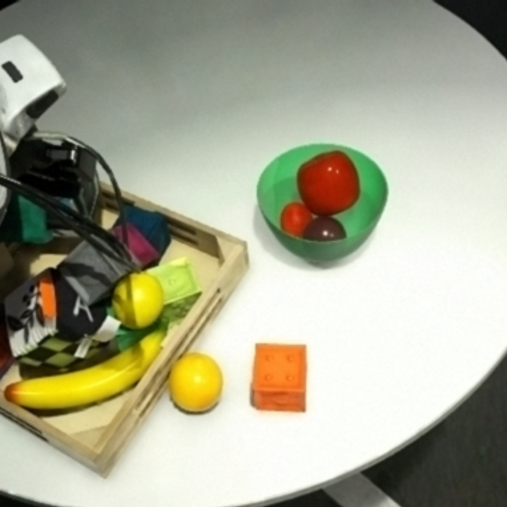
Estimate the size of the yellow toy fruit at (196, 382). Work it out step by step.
True span ≈ 6.0 cm
Endpoints: (196, 352), (196, 411)
Span in pixels = 411 - 352 = 59 px
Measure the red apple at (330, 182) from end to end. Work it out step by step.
True span ≈ 7.4 cm
Endpoints: (298, 194), (357, 174)
Span in pixels = √((357 - 298)² + (194 - 174)²) = 62 px
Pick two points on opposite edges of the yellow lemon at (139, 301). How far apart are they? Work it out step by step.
True span ≈ 5.4 cm
Endpoints: (120, 282), (156, 318)
Span in pixels = √((156 - 120)² + (318 - 282)²) = 51 px
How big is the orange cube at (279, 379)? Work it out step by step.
True span ≈ 7.4 cm
Endpoints: (278, 410), (281, 343)
Span in pixels = √((281 - 278)² + (410 - 343)²) = 67 px
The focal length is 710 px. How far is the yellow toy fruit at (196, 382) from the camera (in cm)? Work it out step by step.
Depth = focal length · true span / span in pixels = 710 · 6.0 / 59 = 72.2 cm
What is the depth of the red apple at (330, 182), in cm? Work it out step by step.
Depth = focal length · true span / span in pixels = 710 · 7.4 / 62 = 84.7 cm
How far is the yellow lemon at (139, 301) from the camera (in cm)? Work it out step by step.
Depth = focal length · true span / span in pixels = 710 · 5.4 / 51 = 75.2 cm
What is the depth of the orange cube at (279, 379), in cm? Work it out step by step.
Depth = focal length · true span / span in pixels = 710 · 7.4 / 67 = 78.4 cm
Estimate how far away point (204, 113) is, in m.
1.043
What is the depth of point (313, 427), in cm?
74.7
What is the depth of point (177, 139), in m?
1.017
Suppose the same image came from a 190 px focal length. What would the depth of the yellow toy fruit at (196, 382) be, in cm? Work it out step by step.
Depth = focal length · true span / span in pixels = 190 · 6.0 / 59 = 19.3 cm
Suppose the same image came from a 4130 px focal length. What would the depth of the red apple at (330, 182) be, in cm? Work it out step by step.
Depth = focal length · true span / span in pixels = 4130 · 7.4 / 62 = 492.9 cm
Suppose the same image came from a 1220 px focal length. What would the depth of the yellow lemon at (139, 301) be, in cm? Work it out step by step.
Depth = focal length · true span / span in pixels = 1220 · 5.4 / 51 = 129.2 cm
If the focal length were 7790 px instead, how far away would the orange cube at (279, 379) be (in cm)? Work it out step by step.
Depth = focal length · true span / span in pixels = 7790 · 7.4 / 67 = 860.4 cm
